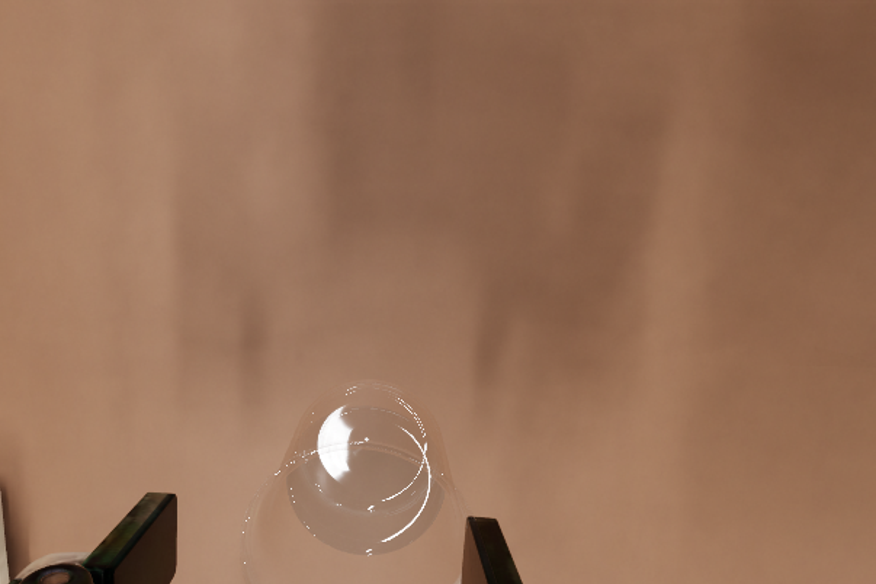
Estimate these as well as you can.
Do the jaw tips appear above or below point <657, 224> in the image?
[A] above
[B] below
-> B
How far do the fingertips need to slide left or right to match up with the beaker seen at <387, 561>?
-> right by 1.7 centimetres
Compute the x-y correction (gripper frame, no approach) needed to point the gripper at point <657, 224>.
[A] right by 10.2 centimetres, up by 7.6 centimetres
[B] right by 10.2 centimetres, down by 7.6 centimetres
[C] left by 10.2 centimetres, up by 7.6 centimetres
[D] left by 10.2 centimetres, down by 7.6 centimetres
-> A
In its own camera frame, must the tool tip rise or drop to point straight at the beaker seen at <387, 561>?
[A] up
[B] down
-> B
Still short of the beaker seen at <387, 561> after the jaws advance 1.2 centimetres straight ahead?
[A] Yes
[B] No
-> A
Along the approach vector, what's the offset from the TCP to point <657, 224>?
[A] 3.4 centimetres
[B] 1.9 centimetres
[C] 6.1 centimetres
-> C
